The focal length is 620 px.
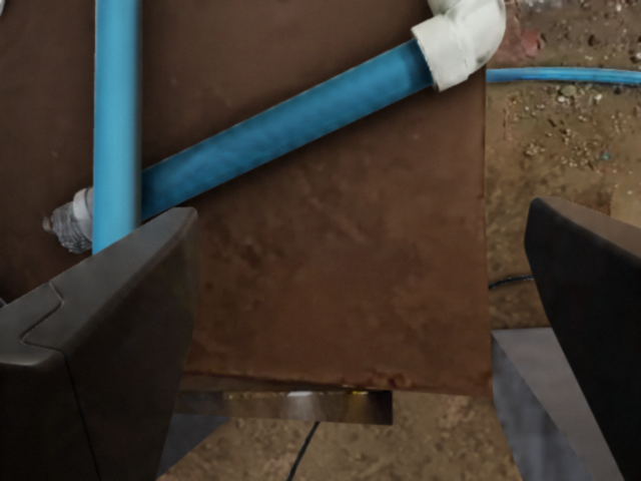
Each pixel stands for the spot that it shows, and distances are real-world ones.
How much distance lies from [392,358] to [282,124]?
0.118m

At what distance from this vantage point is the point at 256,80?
305mm

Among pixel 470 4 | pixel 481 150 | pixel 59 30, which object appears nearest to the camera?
pixel 470 4

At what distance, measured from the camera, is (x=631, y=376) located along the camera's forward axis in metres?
0.083

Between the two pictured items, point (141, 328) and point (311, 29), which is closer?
point (141, 328)

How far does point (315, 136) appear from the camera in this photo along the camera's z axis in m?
0.281

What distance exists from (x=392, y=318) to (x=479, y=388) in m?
0.050

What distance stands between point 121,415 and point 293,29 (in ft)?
0.847

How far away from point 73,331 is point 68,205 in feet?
0.828

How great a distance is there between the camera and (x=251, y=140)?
27.8 cm

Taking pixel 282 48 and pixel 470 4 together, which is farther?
pixel 282 48

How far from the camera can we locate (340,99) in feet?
0.889

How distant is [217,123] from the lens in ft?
1.010

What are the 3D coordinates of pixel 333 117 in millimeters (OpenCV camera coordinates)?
(5, -54, 274)

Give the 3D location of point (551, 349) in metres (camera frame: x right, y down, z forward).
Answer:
(0.326, 0.153, 0.881)

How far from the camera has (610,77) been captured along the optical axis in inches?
42.02

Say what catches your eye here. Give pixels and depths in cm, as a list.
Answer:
- long blue pipe (123, 83): 27.5 cm
- black power cord (289, 477): 78.7 cm

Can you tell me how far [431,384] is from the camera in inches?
11.35
